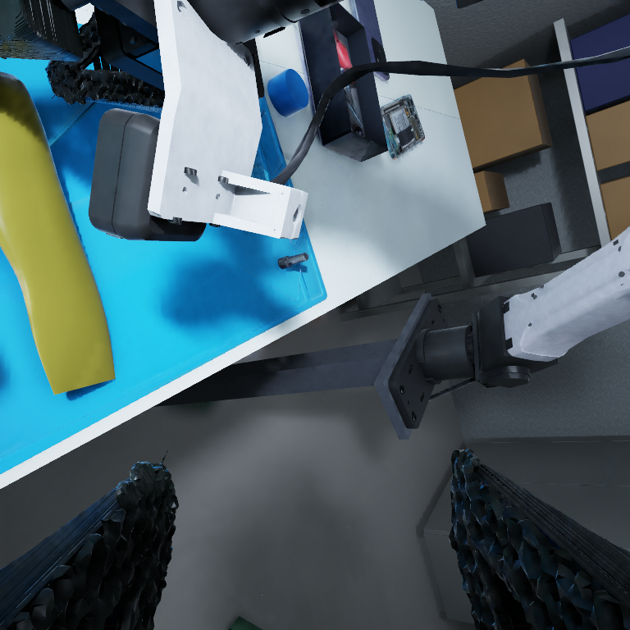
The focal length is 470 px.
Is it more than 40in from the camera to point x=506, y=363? No
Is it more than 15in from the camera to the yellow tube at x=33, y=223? No
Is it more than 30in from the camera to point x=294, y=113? No
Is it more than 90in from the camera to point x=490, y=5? No
